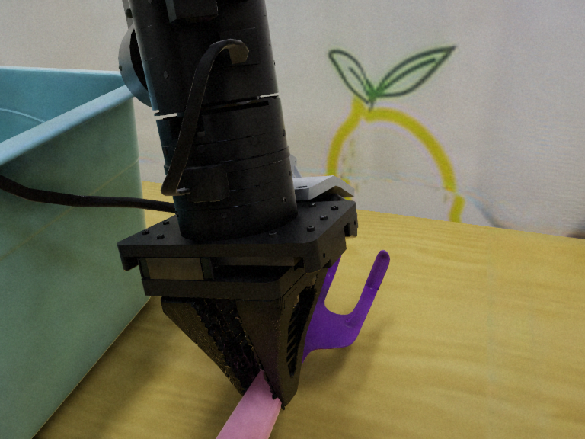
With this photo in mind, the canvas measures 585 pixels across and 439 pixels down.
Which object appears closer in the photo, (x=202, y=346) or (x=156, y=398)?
(x=202, y=346)

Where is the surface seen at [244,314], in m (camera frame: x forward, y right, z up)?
(0.217, -0.020, -0.041)

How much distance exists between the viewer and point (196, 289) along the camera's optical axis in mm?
223

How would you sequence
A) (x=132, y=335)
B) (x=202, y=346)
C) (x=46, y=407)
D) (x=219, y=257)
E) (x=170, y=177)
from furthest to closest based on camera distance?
(x=132, y=335)
(x=46, y=407)
(x=202, y=346)
(x=219, y=257)
(x=170, y=177)

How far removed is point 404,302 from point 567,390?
129 mm

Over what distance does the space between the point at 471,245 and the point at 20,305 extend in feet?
1.208

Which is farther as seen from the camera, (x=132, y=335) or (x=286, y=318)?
(x=132, y=335)

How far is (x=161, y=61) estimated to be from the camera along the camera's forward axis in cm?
20.1

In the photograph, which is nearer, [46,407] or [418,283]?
[46,407]

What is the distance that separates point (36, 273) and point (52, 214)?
3.4 cm

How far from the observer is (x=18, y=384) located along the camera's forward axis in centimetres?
28.4

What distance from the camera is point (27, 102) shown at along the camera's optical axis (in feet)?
1.296

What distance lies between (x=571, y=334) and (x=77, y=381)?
34.9 centimetres

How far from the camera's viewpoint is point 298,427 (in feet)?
0.991

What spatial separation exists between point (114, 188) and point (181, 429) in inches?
6.34

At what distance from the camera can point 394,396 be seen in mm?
317

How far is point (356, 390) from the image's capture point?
32.3cm

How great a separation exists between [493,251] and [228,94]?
339mm

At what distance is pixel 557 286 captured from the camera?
1.320 ft

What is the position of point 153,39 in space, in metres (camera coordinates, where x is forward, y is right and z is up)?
(0.199, -0.055, 0.071)

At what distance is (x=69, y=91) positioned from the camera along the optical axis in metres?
0.379

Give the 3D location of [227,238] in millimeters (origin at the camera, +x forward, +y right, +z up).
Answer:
(216, -28, -8)

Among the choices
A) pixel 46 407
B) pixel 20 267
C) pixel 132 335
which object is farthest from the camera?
pixel 132 335
